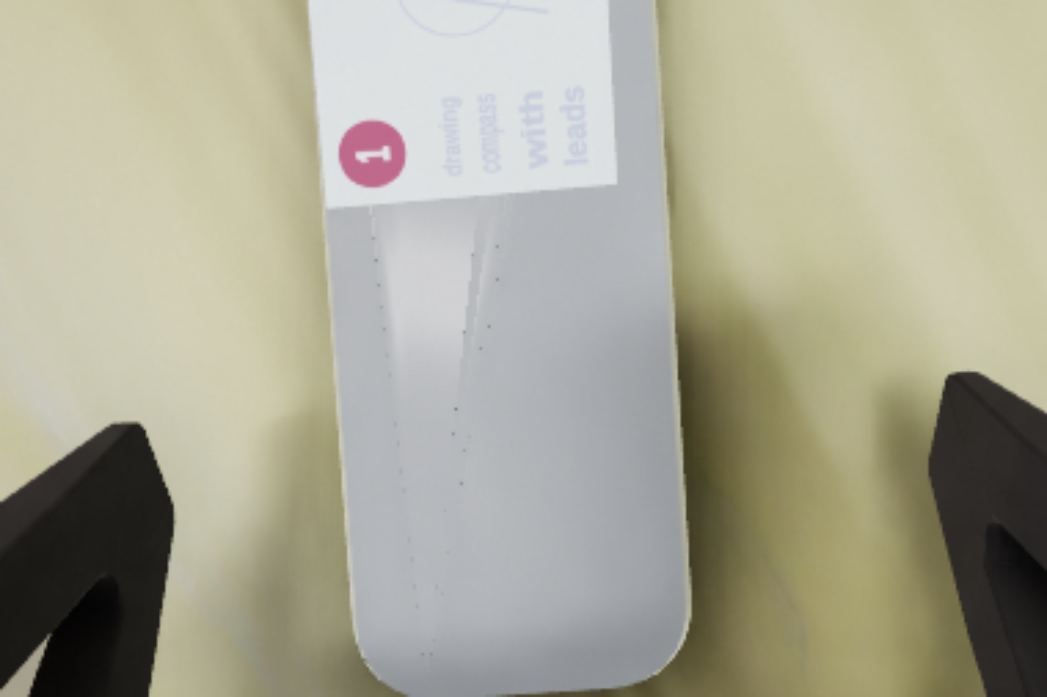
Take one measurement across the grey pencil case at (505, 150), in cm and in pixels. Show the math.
True span ~ 4.2 cm
Edges: (319, 162), (663, 141)
Span in the image = sqrt((663 - 319)**2 + (162 - 141)**2) = 345 px
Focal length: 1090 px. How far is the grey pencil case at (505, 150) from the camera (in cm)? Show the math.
Depth = focal length * true span / span in the image = 1090 * 4.2 / 345 = 13.3 cm
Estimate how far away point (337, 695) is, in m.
0.15
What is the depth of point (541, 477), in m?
0.14
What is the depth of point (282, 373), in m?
0.15
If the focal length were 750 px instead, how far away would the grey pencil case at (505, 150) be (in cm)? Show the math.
Depth = focal length * true span / span in the image = 750 * 4.2 / 345 = 9.1 cm
